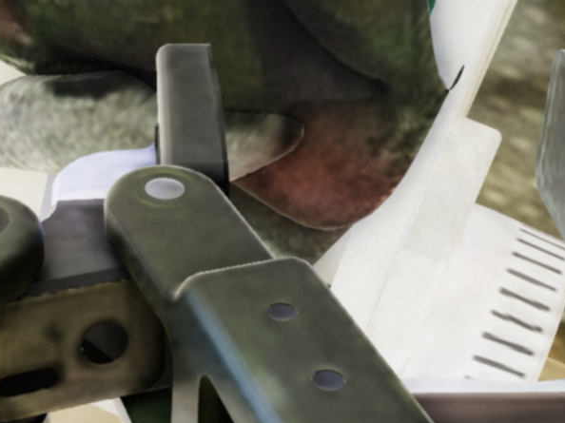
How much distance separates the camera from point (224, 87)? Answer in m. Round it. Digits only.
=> 0.25
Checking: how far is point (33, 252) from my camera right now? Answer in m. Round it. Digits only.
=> 0.12
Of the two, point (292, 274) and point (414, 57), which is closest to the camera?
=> point (292, 274)
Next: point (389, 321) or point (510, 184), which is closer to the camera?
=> point (389, 321)
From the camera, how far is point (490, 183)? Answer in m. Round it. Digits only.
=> 0.97
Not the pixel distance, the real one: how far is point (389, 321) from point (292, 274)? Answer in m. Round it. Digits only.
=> 0.20
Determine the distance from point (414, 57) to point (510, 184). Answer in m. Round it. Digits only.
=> 0.73
